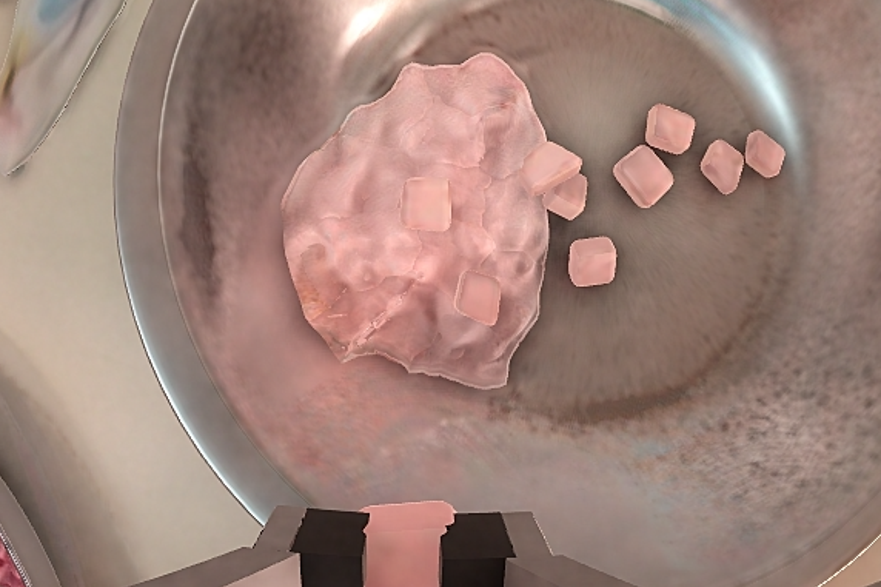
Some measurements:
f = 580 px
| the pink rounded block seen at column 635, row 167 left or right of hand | right |
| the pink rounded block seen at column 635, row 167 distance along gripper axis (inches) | 4.4 |
